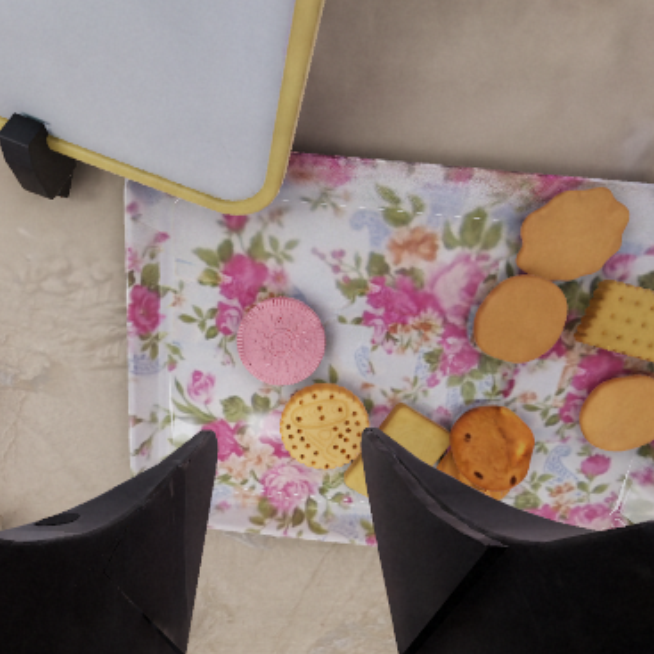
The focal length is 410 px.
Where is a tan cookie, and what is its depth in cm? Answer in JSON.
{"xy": [558, 253], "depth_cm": 18.8}
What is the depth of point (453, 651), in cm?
7.9
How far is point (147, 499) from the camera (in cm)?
8.7
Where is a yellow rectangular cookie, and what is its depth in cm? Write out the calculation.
Position in the image: (626, 321)
Opposite edges: (629, 356), (648, 288)
Size in pixels = √((648 − 629)² + (356 − 288)²) = 71 px
Physical size ≈ 3.3 cm
Depth = focal length × physical size / size in pixels = 410 × 3.3 / 71 = 19.1 cm
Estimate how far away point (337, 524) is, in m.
0.237
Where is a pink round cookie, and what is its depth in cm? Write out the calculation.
Position in the image: (284, 328)
Opposite edges: (249, 373), (312, 310)
Size in pixels = √((312 − 249)² + (373 − 310)²) = 89 px
Physical size ≈ 4.6 cm
Depth = focal length × physical size / size in pixels = 410 × 4.6 / 89 = 21.2 cm
